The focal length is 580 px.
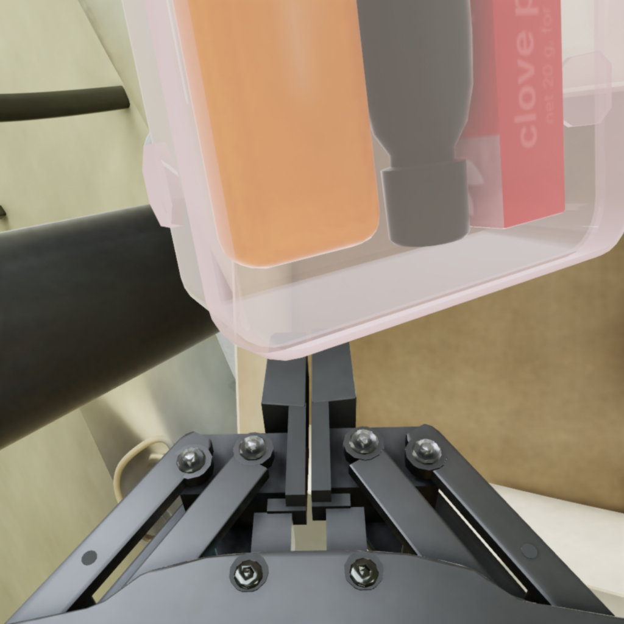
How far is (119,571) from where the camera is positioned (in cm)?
174.7

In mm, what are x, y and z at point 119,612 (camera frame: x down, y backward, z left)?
(38, -72, 24)

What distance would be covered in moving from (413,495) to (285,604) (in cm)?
2.6

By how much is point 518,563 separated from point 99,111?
1.257 metres

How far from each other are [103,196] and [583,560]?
1.281 m

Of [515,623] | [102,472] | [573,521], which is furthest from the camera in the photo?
[102,472]

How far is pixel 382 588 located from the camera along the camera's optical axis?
7.4cm

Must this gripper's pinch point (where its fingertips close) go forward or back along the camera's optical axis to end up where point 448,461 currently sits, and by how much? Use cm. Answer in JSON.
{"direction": "back", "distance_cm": 3.3}

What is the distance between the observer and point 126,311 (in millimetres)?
386

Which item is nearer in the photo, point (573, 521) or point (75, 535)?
point (573, 521)

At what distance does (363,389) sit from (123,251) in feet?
0.629

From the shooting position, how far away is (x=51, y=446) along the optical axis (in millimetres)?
1720

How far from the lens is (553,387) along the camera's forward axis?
29.5cm

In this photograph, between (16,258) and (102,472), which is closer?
(16,258)

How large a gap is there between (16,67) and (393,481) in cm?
154.3

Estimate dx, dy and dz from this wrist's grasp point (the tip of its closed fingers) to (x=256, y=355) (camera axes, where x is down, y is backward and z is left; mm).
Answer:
(17, -199, 31)

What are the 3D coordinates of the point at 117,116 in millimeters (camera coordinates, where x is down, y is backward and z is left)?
(-419, -1243, 416)

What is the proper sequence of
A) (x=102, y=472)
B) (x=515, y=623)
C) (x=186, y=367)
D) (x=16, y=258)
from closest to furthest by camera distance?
(x=515, y=623) → (x=16, y=258) → (x=186, y=367) → (x=102, y=472)

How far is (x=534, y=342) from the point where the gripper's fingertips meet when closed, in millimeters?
201

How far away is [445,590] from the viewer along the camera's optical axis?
0.240 feet

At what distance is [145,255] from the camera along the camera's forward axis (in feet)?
1.359

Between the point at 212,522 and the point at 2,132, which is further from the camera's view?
the point at 2,132

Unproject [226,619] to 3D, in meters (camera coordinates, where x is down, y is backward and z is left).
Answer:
(0.038, -0.071, 0.011)

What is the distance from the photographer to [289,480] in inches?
3.62

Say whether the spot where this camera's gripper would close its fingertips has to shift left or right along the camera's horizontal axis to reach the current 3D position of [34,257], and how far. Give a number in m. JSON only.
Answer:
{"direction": "left", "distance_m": 0.168}

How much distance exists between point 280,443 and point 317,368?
0.053 ft

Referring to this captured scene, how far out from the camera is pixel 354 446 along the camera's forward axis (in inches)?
3.72
